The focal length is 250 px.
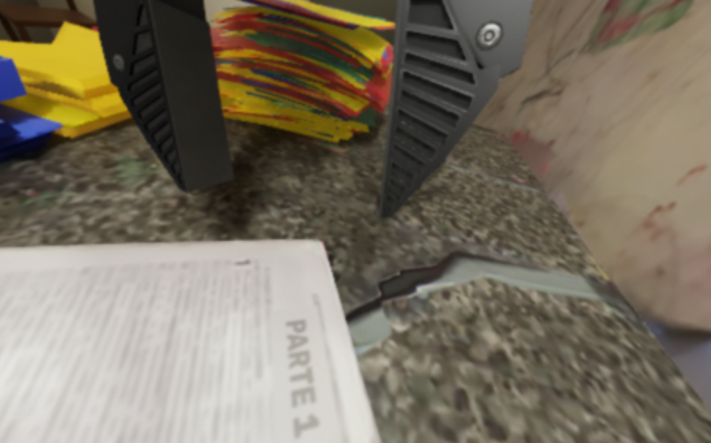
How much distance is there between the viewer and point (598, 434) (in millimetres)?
134

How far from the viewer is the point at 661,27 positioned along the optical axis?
25.9cm

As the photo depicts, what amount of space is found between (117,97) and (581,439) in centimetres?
40.4

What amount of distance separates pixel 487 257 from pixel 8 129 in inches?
13.99

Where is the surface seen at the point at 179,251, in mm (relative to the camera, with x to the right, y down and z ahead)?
(-81, 13, 111)

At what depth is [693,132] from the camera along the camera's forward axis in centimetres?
21.0

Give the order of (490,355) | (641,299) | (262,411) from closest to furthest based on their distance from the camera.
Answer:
(262,411)
(490,355)
(641,299)

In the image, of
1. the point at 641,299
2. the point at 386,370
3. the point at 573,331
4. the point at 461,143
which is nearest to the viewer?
the point at 386,370

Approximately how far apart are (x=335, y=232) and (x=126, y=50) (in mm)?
146

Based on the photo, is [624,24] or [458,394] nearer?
[458,394]

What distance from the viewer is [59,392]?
0.07m

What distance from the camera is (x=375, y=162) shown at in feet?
0.97

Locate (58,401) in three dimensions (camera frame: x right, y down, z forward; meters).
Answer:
(-0.088, 0.053, 0.069)

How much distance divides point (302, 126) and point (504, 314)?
0.894 feet

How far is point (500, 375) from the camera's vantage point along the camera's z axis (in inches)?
5.67

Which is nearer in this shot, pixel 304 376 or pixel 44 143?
pixel 304 376

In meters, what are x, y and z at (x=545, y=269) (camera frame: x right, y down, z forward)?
(0.157, 0.040, 0.221)

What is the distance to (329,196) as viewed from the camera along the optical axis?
22.8cm

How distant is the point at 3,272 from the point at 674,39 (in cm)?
48.0

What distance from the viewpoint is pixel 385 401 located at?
12.1cm

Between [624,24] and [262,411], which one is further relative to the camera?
[624,24]

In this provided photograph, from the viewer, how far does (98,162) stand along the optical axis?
19.2 cm

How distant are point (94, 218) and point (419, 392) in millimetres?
222
